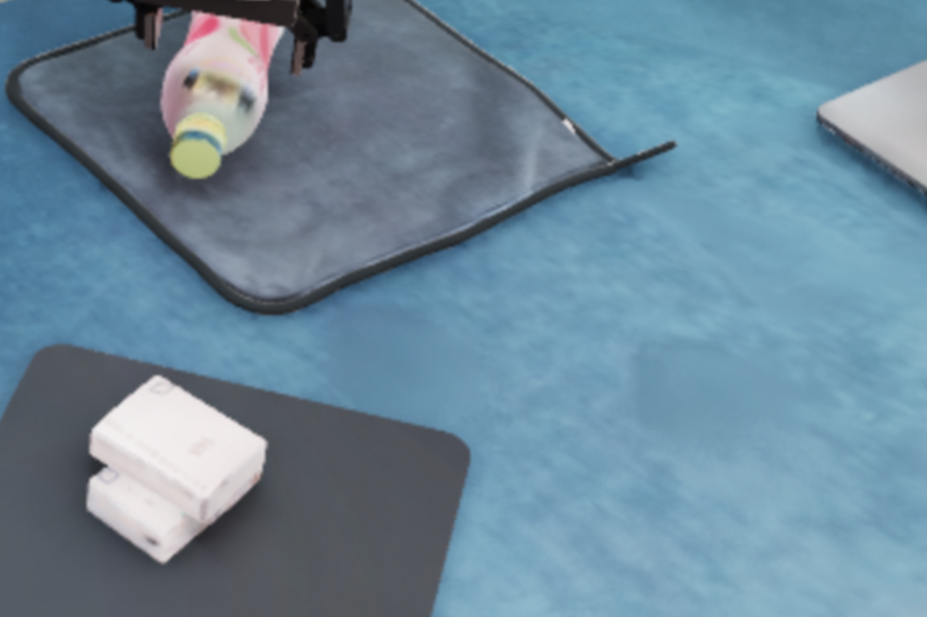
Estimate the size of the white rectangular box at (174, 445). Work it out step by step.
Actual size ≈ 7.5 cm
Opposite edges: (116, 409), (241, 486)
Size in the image = √((241 - 116)² + (486 - 409)²) = 147 px
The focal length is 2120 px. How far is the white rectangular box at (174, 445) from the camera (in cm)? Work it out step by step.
Depth = focal length · actual size / size in the image = 2120 · 7.5 / 147 = 108.2 cm
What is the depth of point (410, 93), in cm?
139.4
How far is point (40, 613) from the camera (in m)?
1.004
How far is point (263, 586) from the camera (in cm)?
103.6
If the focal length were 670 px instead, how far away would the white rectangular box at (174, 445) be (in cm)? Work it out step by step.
Depth = focal length · actual size / size in the image = 670 · 7.5 / 147 = 34.2 cm
